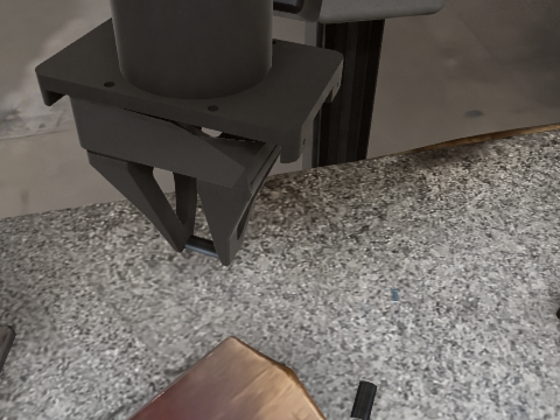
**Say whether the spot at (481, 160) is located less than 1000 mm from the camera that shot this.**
yes

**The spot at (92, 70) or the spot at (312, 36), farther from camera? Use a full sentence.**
Comparing the spot at (312, 36) and the spot at (92, 70), the more distant object is the spot at (312, 36).

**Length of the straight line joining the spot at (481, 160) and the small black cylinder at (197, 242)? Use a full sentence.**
A string stretched from the spot at (481, 160) to the small black cylinder at (197, 242) would measure 287 mm.

